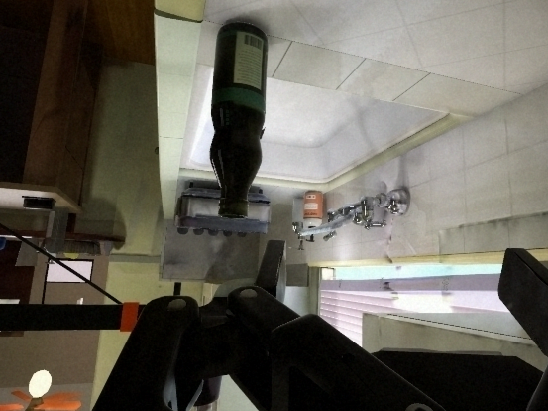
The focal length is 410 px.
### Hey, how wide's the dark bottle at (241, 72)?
I'd put it at 2.4 in.

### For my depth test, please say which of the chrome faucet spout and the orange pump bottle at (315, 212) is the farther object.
It would be the orange pump bottle.

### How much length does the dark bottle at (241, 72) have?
It's about 9.4 in long.

